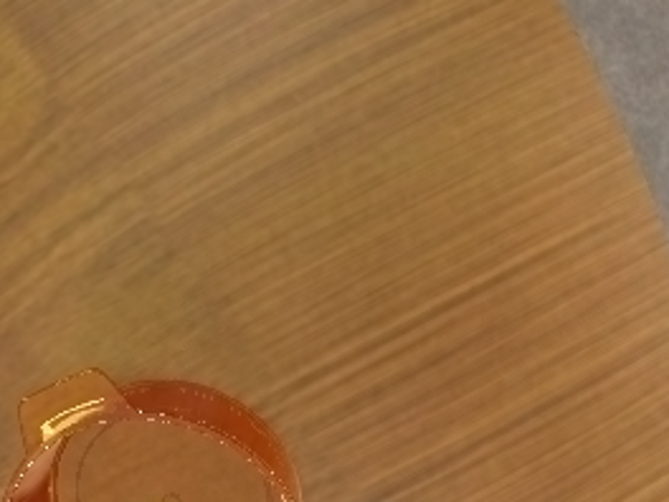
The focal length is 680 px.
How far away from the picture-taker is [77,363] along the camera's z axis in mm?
190

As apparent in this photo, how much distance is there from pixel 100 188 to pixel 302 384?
0.266ft

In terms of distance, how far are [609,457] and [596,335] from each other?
0.136 feet

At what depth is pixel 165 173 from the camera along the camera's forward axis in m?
0.187

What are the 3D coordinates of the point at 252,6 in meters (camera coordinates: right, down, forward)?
(-0.022, -0.070, 0.185)

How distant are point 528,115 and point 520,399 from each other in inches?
3.33

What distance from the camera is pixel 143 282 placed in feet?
0.621

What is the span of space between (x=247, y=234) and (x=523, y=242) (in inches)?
3.12

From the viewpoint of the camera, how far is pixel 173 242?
18.9 cm

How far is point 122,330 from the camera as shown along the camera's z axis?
0.190 meters

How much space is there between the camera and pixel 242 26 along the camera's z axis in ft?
0.607

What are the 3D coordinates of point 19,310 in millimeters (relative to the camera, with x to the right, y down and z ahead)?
(-93, 15, 187)

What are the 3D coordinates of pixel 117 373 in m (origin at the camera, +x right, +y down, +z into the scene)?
(-0.064, 0.035, 0.191)

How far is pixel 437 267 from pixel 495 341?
28 mm

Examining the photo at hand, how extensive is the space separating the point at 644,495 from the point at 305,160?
0.156 meters

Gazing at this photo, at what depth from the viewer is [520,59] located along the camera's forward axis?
0.626 ft

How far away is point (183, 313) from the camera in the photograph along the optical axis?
191 mm

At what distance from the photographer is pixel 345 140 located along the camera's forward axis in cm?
19.0
